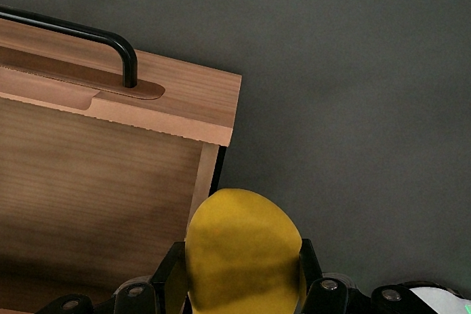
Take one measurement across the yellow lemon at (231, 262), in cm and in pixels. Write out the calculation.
True span: about 4.6 cm
Opposite edges: (185, 262), (299, 262)
Span in the image = 299 - 185 = 114 px
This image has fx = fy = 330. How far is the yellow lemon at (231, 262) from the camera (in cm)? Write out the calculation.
Depth = focal length * true span / span in the image = 330 * 4.6 / 114 = 13.3 cm
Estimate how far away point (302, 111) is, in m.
0.381
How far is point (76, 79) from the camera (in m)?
0.226
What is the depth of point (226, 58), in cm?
35.3
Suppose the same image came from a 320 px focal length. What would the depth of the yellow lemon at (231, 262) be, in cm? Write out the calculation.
Depth = focal length * true span / span in the image = 320 * 4.6 / 114 = 12.9 cm
